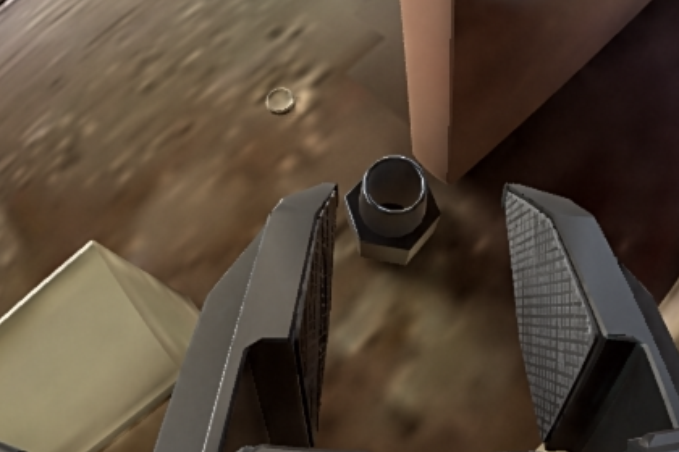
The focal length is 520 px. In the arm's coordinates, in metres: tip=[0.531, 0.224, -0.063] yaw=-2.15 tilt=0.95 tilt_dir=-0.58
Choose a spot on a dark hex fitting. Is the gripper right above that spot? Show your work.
Dark hex fitting: at (419, 218)
Going straight down, the gripper lands at: (424, 196)
Error right in the picture ≈ 0.000 m
Error up in the picture ≈ -0.002 m
Picture right, in the arm's axes = (cos(yaw), sin(yaw)) = (cos(-2.15), sin(-2.15)) = (-0.547, -0.837)
Picture up, in the arm's axes = (-sin(yaw), cos(yaw)) = (0.837, -0.547)
Move = error right × picture right + error up × picture up = 0.000 × (-0.547, -0.837) + (-0.002) × (0.837, -0.547) = (-0.002, 0.001) m
Goal = tip + move = (0.531, 0.224) + (-0.002, 0.001) = (0.529, 0.225) m
Length of the move = √((-0.002)² + 0.001²) = 0.002 m
Lined up (within 0.02 m)? 0.002 < 0.02, so yes
